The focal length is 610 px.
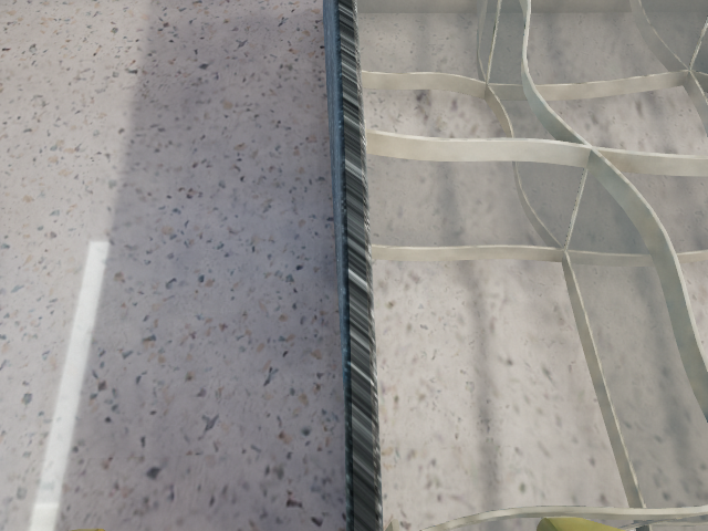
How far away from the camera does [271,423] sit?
0.194 meters

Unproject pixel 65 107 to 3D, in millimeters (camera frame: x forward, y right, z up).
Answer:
(259, -123, 67)

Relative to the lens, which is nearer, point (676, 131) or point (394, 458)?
point (394, 458)

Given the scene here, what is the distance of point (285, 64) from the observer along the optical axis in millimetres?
274

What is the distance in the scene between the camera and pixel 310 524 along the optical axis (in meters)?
0.179

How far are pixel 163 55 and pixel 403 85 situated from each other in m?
0.118

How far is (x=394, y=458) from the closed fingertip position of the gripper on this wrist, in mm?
102

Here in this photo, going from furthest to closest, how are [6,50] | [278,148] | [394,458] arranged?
1. [6,50]
2. [278,148]
3. [394,458]

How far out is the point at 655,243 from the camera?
13.5cm

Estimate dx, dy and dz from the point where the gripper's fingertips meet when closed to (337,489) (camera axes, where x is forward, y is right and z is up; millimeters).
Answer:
(94, 0, -26)

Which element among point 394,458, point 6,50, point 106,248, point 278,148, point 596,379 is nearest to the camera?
point 596,379

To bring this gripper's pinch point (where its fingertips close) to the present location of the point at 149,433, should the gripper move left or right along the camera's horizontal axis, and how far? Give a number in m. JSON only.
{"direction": "left", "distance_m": 0.060}

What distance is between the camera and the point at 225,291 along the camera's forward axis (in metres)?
0.217

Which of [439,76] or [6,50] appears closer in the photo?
[439,76]

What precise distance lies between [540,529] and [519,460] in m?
0.108

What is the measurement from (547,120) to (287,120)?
0.131m

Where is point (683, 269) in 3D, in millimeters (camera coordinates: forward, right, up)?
(225, 122, -1)

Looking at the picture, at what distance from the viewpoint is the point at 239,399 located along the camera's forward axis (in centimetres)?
19.7

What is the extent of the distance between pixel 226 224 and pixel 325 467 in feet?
0.321

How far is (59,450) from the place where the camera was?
0.188 metres

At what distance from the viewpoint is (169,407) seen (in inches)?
7.70

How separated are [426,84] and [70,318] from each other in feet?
0.506

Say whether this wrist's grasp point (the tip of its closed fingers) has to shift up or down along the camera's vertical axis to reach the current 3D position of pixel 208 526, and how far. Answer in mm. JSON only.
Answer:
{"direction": "down", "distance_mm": 34}

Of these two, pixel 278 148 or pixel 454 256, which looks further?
pixel 278 148

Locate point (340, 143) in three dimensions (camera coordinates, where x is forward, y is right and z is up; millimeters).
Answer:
(118, -3, 24)

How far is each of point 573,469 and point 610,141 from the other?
0.140 m

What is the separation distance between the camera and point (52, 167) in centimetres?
24.3
